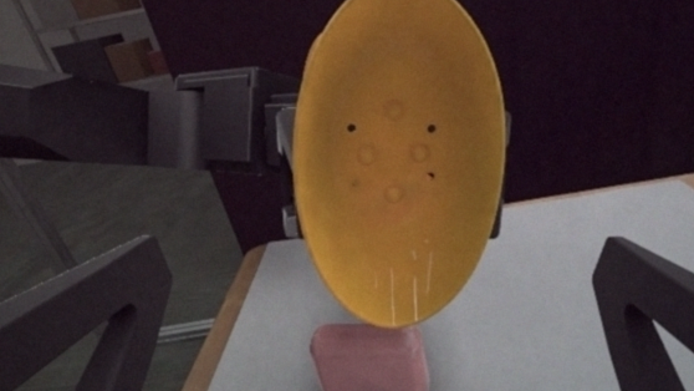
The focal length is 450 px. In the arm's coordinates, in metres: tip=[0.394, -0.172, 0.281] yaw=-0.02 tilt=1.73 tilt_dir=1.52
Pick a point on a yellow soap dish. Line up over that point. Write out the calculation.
Yellow soap dish: at (391, 244)
Where the gripper would land: below the picture
Gap right in the picture ≈ -0.008 m
Gap up in the picture ≈ 0.089 m
Picture right, in the arm's axes = (cos(yaw), sin(yaw)) = (cos(-0.02), sin(-0.02)) = (1.000, -0.020)
Picture up, in the arm's axes = (-sin(yaw), cos(yaw)) = (0.020, 1.000)
Move = gap right · picture right + gap up · picture up = -0.008 · (1.000, -0.020) + 0.089 · (0.020, 1.000) = (-0.006, 0.089) m
New position = tip + move = (0.394, -0.172) + (-0.006, 0.089) = (0.388, -0.083) m
Length of the move = √((-0.006)² + 0.089²) = 0.089 m
Lined up already (within 0.02 m)? 0.089 ≥ 0.02, so no
